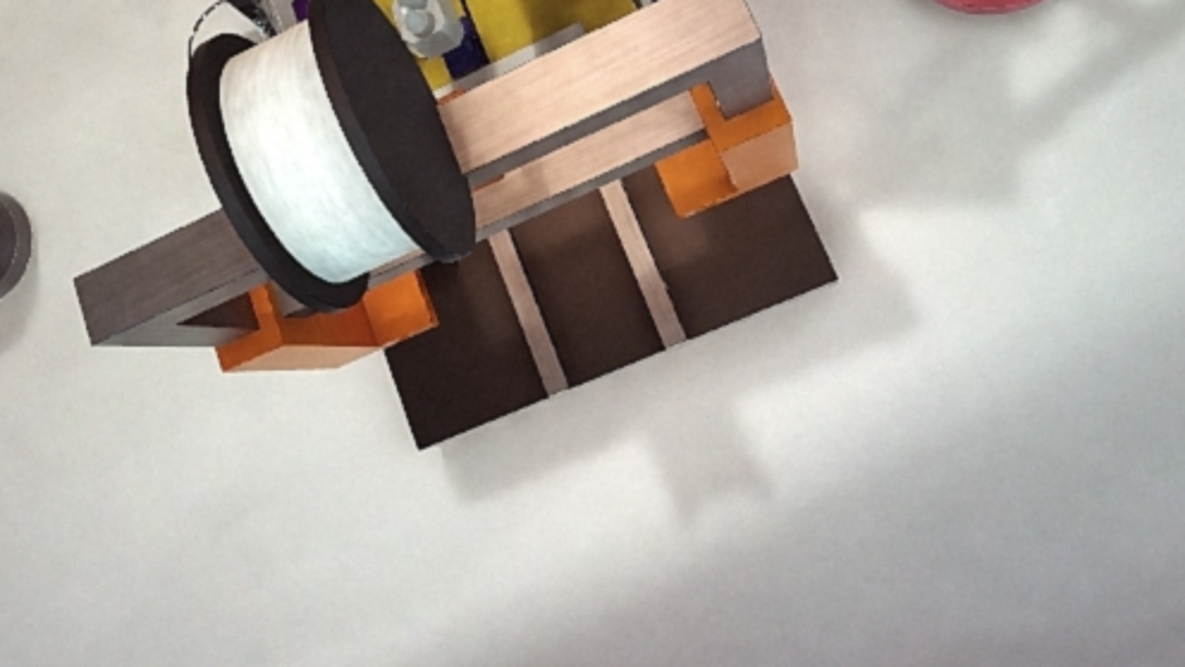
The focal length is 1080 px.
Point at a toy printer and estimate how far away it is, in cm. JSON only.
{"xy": [596, 156], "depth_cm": 34.0}
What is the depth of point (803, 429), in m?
0.469
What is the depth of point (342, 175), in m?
0.222
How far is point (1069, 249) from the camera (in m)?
0.451
